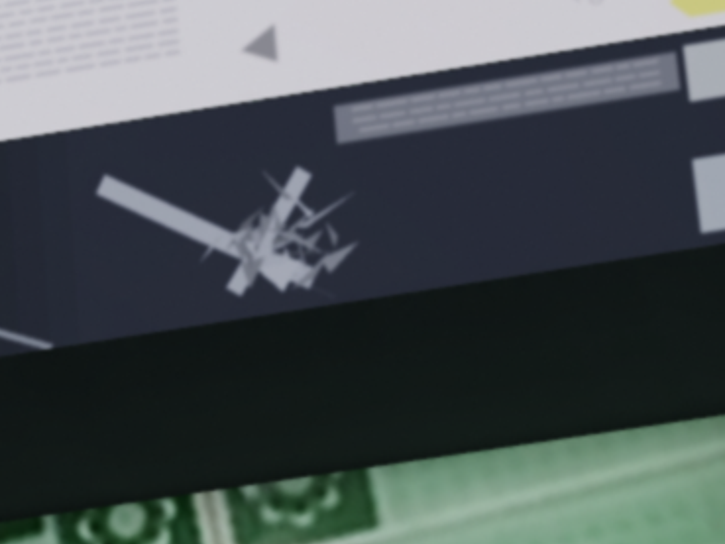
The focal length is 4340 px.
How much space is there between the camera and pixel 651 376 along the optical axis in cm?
100.3

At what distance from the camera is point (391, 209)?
936 millimetres

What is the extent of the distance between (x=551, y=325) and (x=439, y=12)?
7.4cm

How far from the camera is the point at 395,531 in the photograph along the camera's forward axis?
3.435 ft

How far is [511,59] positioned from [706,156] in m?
0.049

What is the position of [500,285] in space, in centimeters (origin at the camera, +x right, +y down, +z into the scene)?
(2.9, 0.3, 93.1)

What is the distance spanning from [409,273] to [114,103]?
8.0 cm

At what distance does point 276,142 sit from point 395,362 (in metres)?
0.062

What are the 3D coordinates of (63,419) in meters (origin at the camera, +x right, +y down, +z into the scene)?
(-0.068, 0.034, 0.992)

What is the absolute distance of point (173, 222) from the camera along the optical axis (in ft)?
3.102

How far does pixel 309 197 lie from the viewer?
0.941m

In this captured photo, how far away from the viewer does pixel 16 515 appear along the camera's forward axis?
1.063m

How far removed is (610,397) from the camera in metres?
1.016

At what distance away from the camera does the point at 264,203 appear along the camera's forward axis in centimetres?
94.3

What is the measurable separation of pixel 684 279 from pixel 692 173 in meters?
0.027

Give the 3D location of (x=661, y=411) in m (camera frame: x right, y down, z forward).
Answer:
(0.071, 0.033, 1.030)

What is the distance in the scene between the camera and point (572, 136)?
932 millimetres
